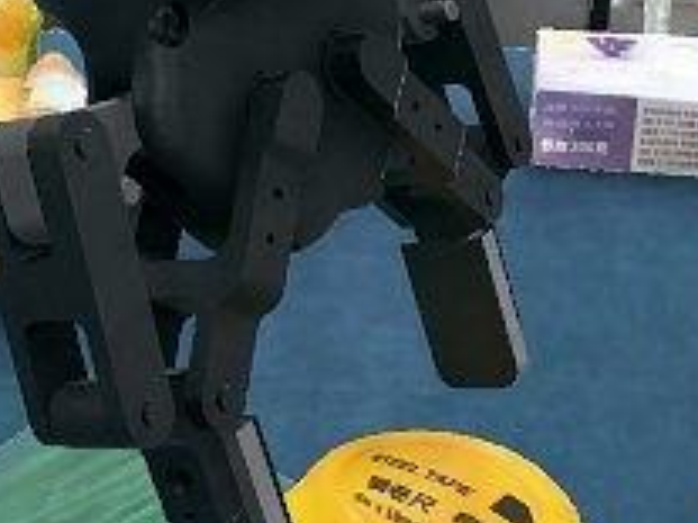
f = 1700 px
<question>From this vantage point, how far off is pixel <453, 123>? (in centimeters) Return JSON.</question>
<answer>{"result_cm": 36.8}</answer>
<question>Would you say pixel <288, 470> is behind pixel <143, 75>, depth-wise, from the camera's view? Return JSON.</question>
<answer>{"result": true}</answer>
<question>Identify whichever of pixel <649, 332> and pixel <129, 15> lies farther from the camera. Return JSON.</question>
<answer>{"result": "pixel <649, 332>"}</answer>
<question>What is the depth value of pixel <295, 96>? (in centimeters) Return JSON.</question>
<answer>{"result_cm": 32.1}</answer>
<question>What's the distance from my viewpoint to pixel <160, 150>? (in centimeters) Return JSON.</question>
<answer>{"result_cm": 30.9}</answer>
